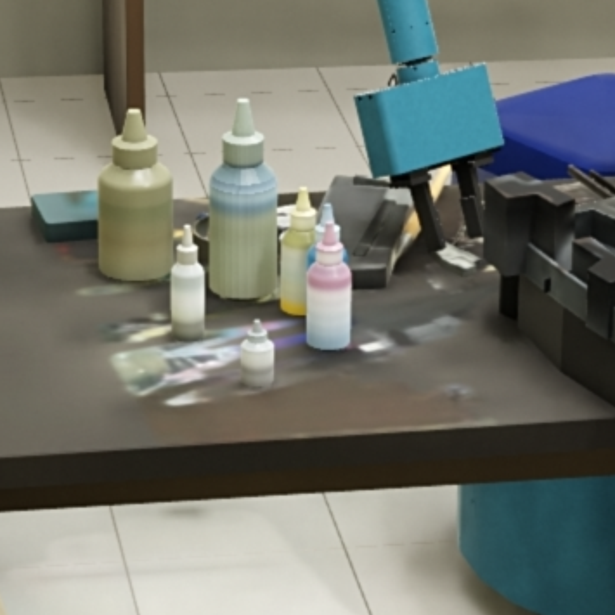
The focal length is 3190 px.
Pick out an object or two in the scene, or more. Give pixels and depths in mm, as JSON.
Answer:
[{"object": "pale green bottle", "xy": [246, 179], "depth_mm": 3029}, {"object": "small white bottle", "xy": [186, 312], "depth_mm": 2972}, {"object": "olive bottle", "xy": [146, 215], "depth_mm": 3084}, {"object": "pink-topped squeeze bottle", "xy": [326, 297], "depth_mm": 2946}]

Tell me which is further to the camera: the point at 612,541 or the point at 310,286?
the point at 612,541

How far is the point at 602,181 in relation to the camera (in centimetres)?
330.8

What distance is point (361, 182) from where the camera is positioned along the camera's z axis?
3298 mm

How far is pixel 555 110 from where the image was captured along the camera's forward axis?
14.555 feet

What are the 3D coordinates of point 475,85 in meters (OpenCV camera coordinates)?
(0.166, -0.219, 3.147)

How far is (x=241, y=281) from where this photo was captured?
306.3 cm

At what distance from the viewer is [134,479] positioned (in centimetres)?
279.4

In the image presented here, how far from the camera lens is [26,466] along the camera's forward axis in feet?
9.096

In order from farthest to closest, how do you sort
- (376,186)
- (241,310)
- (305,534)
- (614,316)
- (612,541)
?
(305,534), (612,541), (376,186), (241,310), (614,316)

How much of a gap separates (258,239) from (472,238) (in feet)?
0.793

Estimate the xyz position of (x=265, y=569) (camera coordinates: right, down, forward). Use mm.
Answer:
(-53, 336, 4098)

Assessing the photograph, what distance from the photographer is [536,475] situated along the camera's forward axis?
294.8cm

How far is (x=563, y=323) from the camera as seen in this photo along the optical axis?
291.1 cm

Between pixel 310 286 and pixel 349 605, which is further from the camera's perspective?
pixel 349 605

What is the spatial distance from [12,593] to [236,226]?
112.4 cm

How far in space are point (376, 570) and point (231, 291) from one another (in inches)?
43.28

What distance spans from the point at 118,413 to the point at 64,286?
292mm
